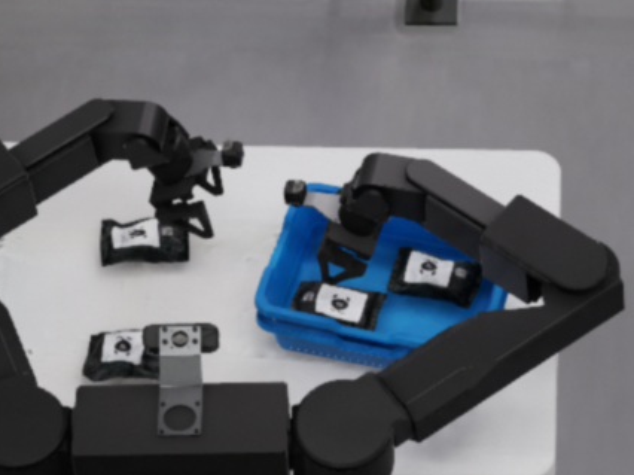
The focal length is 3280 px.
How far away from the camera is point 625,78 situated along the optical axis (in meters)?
5.799

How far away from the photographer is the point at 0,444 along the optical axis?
13.086 ft

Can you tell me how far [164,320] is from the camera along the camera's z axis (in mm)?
4508

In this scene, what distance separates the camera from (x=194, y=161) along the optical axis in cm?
435.9

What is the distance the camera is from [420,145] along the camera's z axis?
5712 mm

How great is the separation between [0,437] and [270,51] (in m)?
1.990

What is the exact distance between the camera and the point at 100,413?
4.008 metres

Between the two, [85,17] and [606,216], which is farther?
[85,17]

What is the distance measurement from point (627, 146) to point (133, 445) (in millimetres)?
1924

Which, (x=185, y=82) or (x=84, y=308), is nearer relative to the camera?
(x=84, y=308)

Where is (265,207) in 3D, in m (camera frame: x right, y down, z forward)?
(-0.073, -0.042, 4.637)

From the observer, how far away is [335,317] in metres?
4.419

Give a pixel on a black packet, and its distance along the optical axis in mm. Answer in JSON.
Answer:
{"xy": [133, 247], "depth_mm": 4557}

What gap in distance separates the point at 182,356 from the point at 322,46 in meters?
1.929

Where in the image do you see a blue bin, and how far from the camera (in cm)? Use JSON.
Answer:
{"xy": [381, 359], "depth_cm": 440.4}

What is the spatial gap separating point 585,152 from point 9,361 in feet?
6.040

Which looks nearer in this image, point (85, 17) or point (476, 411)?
point (476, 411)

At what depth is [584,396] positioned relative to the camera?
5333 millimetres

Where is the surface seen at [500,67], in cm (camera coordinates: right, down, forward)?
(32.7, -30.2, 582.7)
